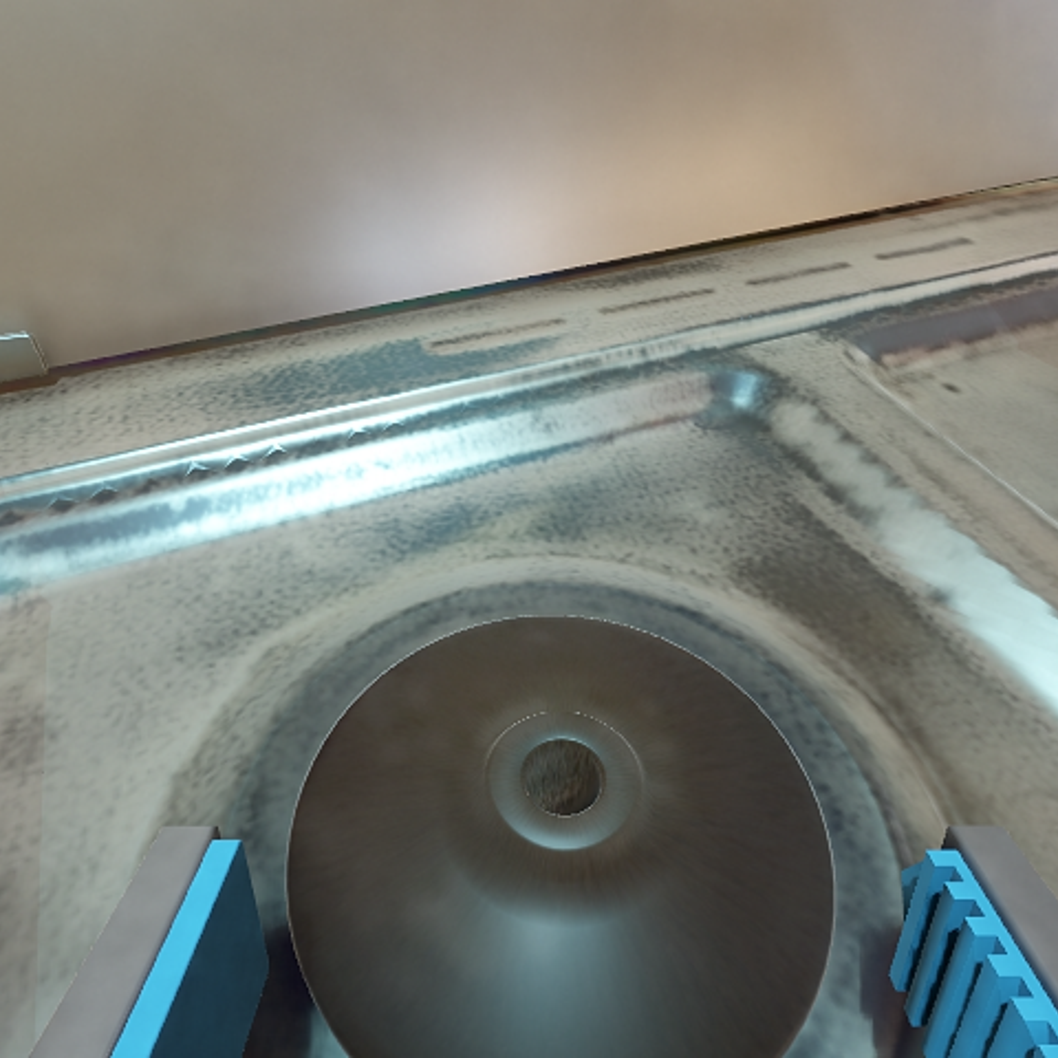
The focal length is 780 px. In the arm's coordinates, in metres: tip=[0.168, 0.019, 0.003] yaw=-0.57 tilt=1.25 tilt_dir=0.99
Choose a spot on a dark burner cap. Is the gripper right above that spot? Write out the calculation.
Dark burner cap: at (673, 895)
Where the gripper would land: (574, 945)
Gap right in the picture ≈ 0.013 m
Gap up in the picture ≈ 0.005 m
Picture right, in the arm's axes = (cos(yaw), sin(yaw)) = (cos(-0.57), sin(-0.57)) = (0.842, -0.540)
Picture up, in the arm's axes = (-sin(yaw), cos(yaw)) = (0.540, 0.842)
Move = gap right × picture right + gap up × picture up = 0.013 × (0.842, -0.540) + 0.005 × (0.540, 0.842) = (0.014, -0.003) m
New position = tip + move = (0.168, 0.019) + (0.014, -0.003) = (0.182, 0.016) m
Length of the move = √(0.014² + (-0.003)²) = 0.014 m
Lined up (within 0.02 m)? 0.014 < 0.02, so yes
